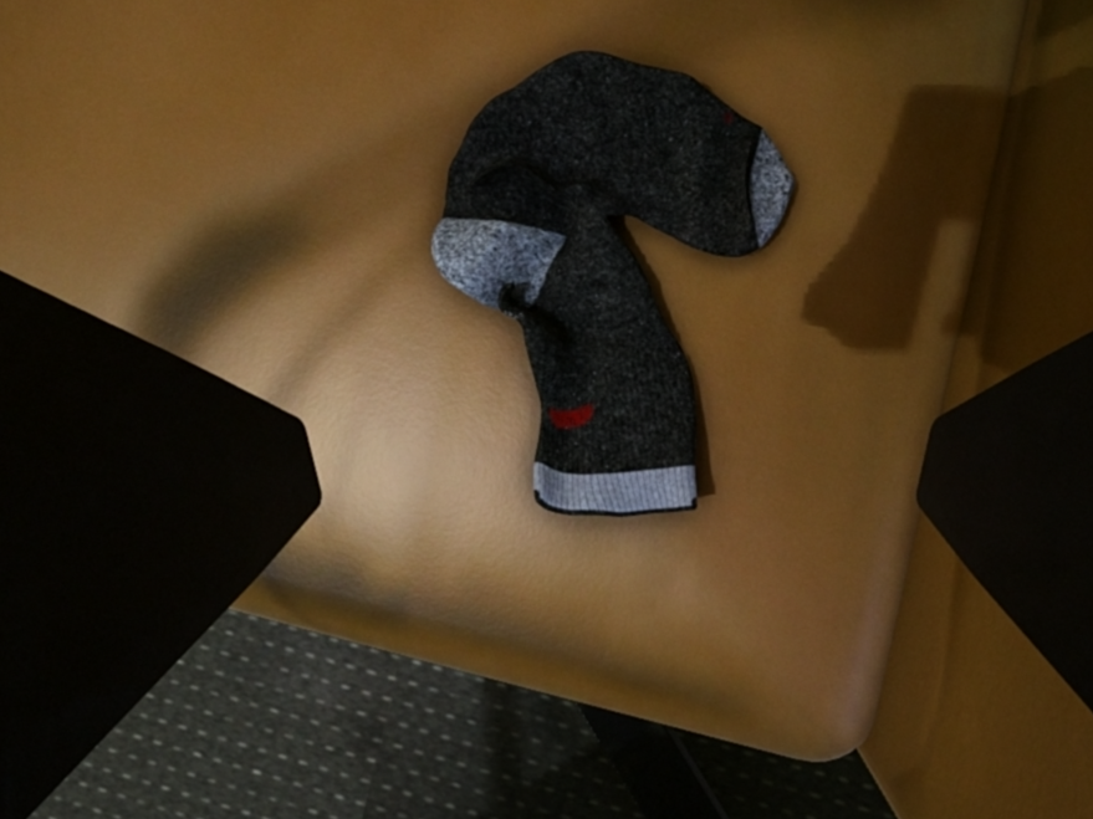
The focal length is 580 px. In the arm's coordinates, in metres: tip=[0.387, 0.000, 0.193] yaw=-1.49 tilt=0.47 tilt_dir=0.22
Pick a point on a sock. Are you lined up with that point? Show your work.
Sock: pixel (550, 165)
Spot straight below the gripper: (658, 433)
Error right in the image ≈ -0.046 m
Error up in the image ≈ 0.114 m
Image right, in the arm's axes = (cos(yaw), sin(yaw)) = (cos(-1.49), sin(-1.49)) = (0.081, -0.997)
Image up, in the arm's axes = (-sin(yaw), cos(yaw)) = (0.997, 0.081)
Move = error right × image right + error up × image up = -0.046 × (0.081, -0.997) + 0.114 × (0.997, 0.081) = (0.110, 0.055) m
Goal = tip + move = (0.387, 0.000) + (0.110, 0.055) = (0.497, 0.055) m
Length of the move = √(0.110² + 0.055²) = 0.123 m
Lined up (within 0.02 m)? 0.123 ≥ 0.02, so no
